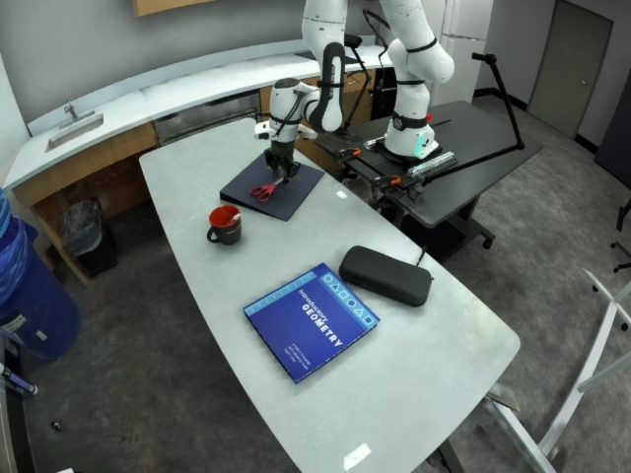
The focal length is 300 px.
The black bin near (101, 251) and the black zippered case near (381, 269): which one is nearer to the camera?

the black zippered case

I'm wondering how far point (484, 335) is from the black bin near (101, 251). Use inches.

78.5 in

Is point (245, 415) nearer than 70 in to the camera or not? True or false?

true

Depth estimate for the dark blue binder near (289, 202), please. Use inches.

38.1 in

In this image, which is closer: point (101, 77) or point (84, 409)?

point (84, 409)

